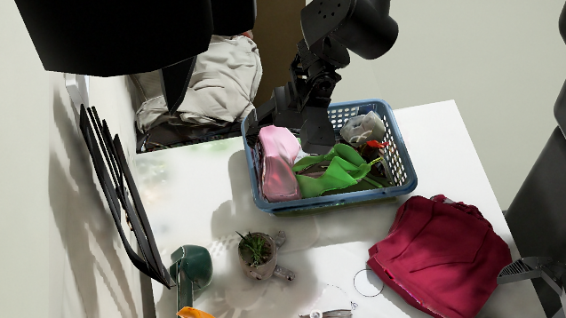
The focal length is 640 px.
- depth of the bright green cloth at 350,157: 118.7cm
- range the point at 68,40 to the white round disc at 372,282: 74.2cm
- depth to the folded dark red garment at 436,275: 108.8cm
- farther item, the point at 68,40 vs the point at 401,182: The point at 401,182
